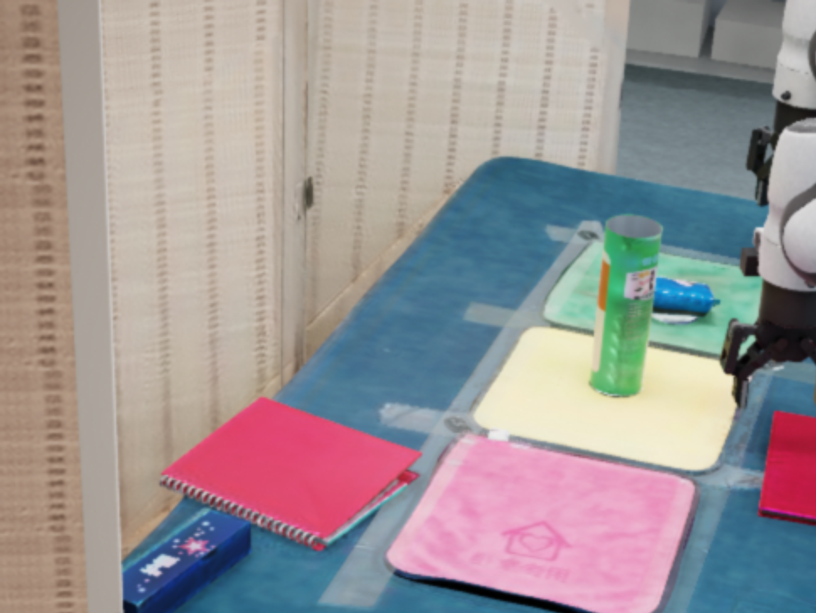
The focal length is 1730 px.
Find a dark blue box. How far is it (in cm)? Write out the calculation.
Pixel: (190, 558)
Edge pixels: (158, 538), (199, 592)
Size in the image = √((199 - 158)² + (592 - 538)²) = 68 px
True size ≈ 6.7 cm
Depth = focal length × true size / size in the image = 1730 × 6.7 / 68 = 170.5 cm
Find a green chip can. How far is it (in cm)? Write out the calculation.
Pixel: (623, 234)
Edge pixels: (613, 397), (635, 215)
Size in the image = √((635 - 613)² + (397 - 215)²) = 183 px
True size ≈ 21.7 cm
Depth = focal length × true size / size in the image = 1730 × 21.7 / 183 = 205.1 cm
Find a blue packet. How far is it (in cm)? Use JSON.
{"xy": [677, 295], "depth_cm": 224.2}
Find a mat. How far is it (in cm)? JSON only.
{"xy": [695, 379], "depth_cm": 213.2}
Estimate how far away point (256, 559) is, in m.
1.742
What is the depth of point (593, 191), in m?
2.643
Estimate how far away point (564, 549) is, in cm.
178.9
